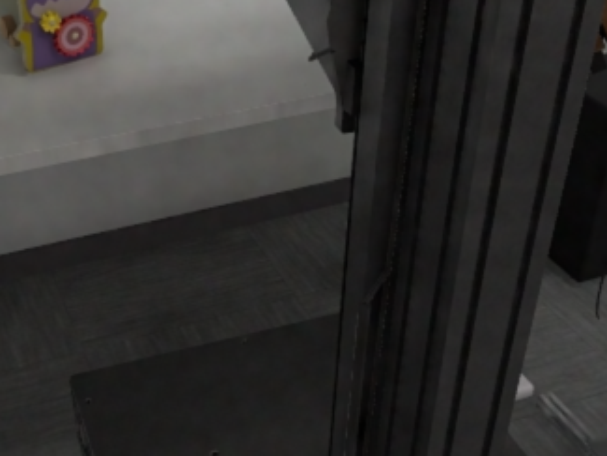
Which is at less depth: the surface at [139, 382] or the surface at [557, 402]? Answer: The surface at [139, 382].
What distance is the colourful wooden peg toy seen at [42, 10] from the camera at? Answer: 4 ft.
Which is closer to where the photo was taken from, the surface at [477, 75] or the surface at [228, 66]? Answer: The surface at [477, 75].
I want to know how far the surface at [419, 447] is from the camera. Answer: 3 ft.
Need the farther of the surface at [169, 374] and the surface at [563, 376] from the camera. Answer: The surface at [563, 376].
Can you estimate how far the surface at [563, 376] is from the surface at [419, 447]? Answer: 4 ft.
